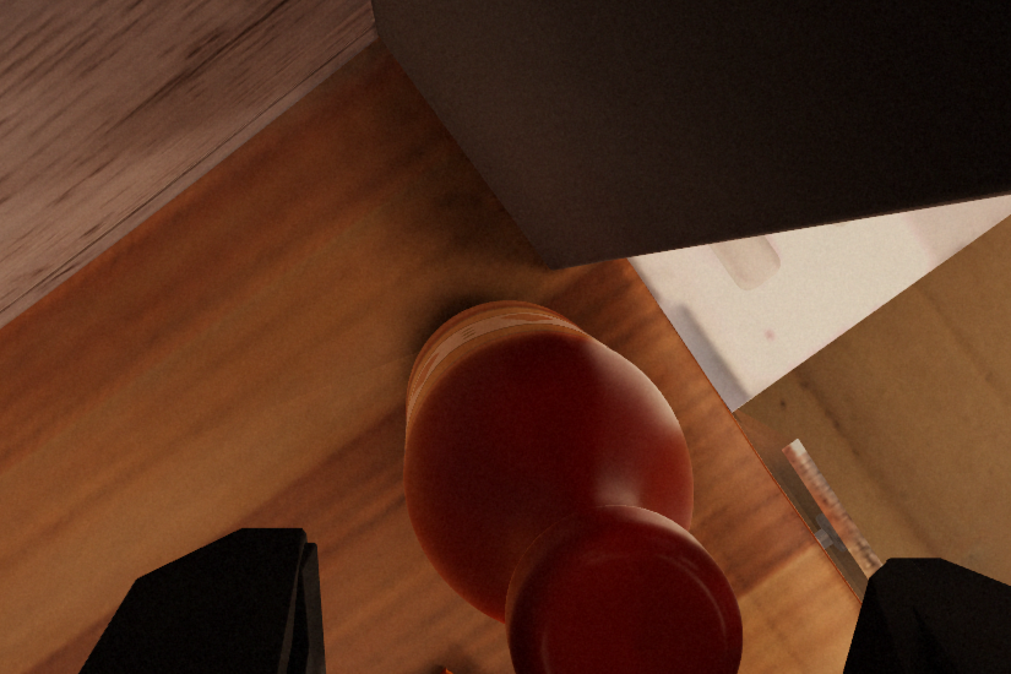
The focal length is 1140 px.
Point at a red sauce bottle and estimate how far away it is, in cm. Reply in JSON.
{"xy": [550, 458], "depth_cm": 10.4}
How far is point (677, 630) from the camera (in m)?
0.08
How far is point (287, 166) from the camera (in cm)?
18.6
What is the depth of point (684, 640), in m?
0.08
